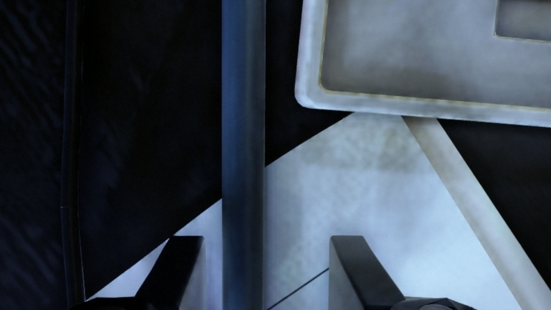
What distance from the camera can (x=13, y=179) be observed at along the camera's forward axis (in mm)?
115

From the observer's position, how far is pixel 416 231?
11.7 centimetres

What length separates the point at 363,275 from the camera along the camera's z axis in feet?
0.27

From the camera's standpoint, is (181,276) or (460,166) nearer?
(181,276)

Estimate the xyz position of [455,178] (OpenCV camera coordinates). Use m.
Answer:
(0.041, 0.005, 0.118)

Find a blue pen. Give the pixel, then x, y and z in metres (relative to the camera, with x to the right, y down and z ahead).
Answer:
(235,252), at (-0.008, 0.020, 0.107)

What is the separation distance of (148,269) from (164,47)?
0.05m

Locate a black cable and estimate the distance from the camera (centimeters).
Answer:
[68,204], 10.6 centimeters

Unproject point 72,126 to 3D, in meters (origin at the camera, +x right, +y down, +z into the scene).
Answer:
(-0.044, -0.006, 0.109)

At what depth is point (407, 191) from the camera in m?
0.12

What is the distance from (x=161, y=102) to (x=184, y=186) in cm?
2.0

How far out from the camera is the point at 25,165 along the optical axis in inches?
4.52

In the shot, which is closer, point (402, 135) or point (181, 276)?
point (181, 276)

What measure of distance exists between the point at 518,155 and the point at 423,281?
3.7 centimetres

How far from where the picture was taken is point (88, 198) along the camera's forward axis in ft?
0.38

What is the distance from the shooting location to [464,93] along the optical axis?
10.1cm

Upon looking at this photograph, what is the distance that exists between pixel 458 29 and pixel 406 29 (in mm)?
10

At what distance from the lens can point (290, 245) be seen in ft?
0.38

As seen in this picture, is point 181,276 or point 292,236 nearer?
point 181,276
